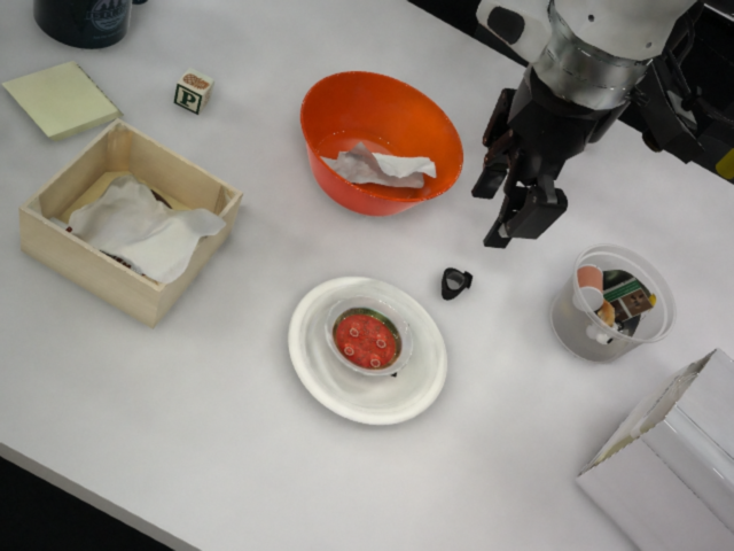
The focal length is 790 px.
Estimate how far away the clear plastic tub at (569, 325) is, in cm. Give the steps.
Real size ~ 12.3 cm
Opposite edges: (586, 361), (644, 258)
Apparent size = sqrt((644 - 586)**2 + (361 - 258)**2) = 118 px
Depth = focal length * real size / apparent size = 790 * 12.3 / 118 = 82.3 cm
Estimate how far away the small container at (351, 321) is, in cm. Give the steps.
Real size ~ 8.4 cm
Opposite edges: (324, 335), (412, 335)
Apparent size = 412 - 324 = 88 px
Depth = focal length * real size / apparent size = 790 * 8.4 / 88 = 75.4 cm
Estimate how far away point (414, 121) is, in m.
0.868
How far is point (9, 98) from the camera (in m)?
0.758
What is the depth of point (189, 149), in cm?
79.5
